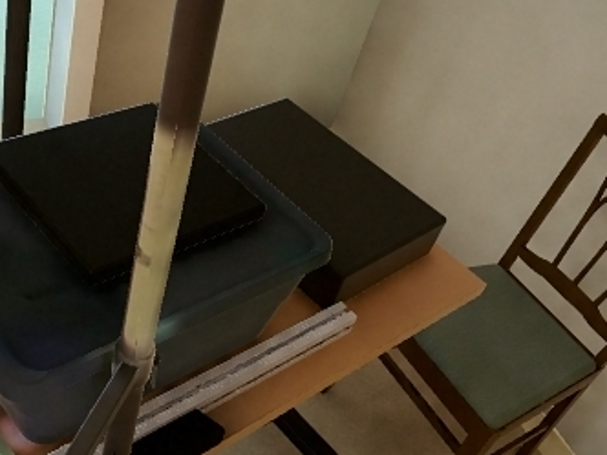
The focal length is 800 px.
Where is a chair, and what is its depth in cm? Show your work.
Position in the image: (470, 344)
Edge pixels: (477, 266), (597, 375)
Apparent span = sqrt((597 - 477)^2 + (375 - 266)^2) = 162 px
True span ≈ 39.0 cm
Depth = focal length * true span / apparent span = 800 * 39.0 / 162 = 192.6 cm
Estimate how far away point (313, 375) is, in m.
1.225
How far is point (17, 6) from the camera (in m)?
1.120
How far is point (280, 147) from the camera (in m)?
1.482
